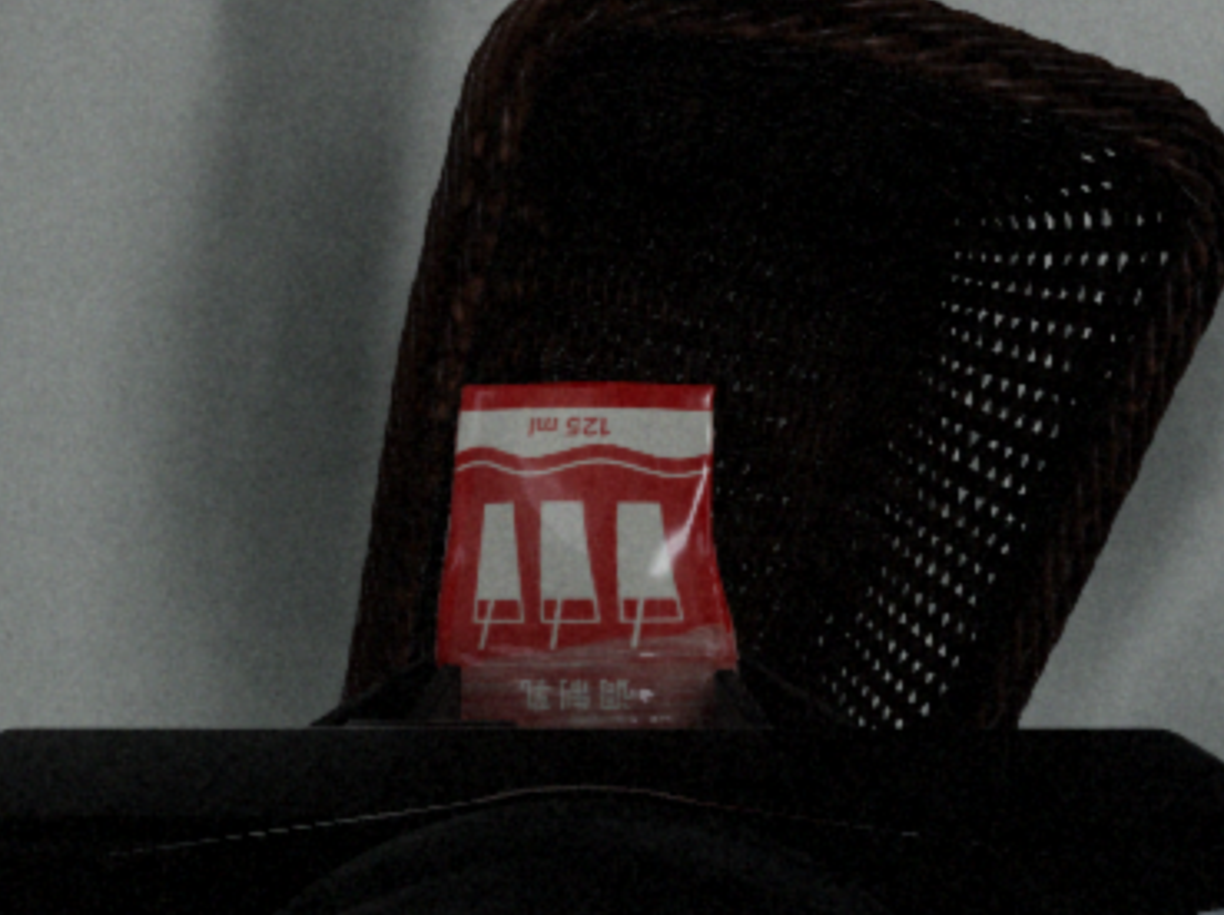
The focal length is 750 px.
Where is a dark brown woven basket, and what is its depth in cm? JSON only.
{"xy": [840, 94], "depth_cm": 18.8}
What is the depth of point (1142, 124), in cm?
17.0
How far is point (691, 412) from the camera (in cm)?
13.0
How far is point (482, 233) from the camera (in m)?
0.161
